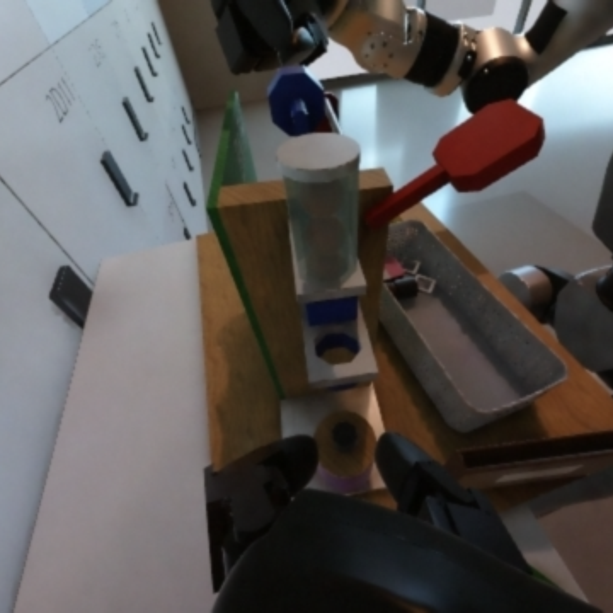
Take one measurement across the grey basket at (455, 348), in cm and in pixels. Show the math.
Real size ≈ 11.4 cm
Edges: (411, 369), (489, 291)
Size in the image = √((489 - 411)² + (369 - 291)²) = 110 px
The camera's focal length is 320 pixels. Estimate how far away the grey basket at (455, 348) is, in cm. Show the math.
Distance = focal length × real size / size in the image = 320 × 11.4 / 110 = 33.2 cm
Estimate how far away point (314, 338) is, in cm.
13.7
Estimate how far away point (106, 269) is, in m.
0.483
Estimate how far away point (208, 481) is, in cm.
11.4
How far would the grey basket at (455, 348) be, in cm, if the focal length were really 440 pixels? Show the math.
Distance = focal length × real size / size in the image = 440 × 11.4 / 110 = 45.6 cm
